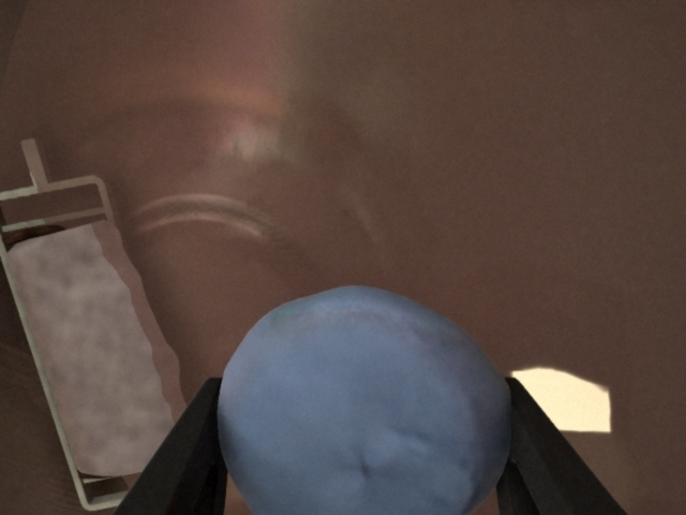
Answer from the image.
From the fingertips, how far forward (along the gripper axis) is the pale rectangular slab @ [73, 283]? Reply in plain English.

Along the tool axis, the pale rectangular slab @ [73, 283] sits beyond the tool tip by 3.5 centimetres.

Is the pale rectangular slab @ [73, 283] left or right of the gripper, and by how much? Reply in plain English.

I need to move sideways to line up with the pale rectangular slab @ [73, 283], and the move is 7.3 centimetres to the left.

